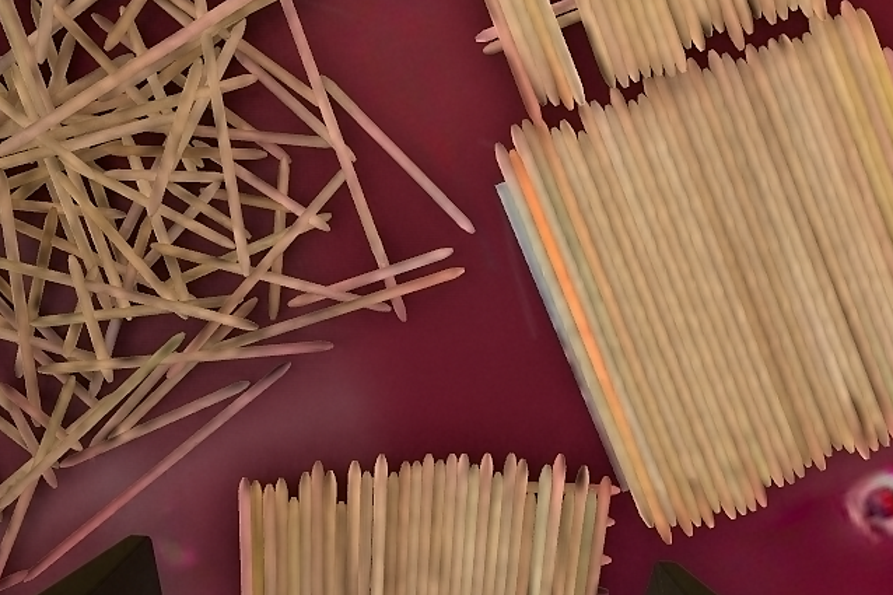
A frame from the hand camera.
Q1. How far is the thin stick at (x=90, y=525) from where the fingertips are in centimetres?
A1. 5.5 cm

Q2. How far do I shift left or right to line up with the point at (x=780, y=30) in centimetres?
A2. right 6.0 cm

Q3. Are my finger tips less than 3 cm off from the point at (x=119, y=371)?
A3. no

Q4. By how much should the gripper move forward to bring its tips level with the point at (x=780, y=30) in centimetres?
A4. 5.4 cm

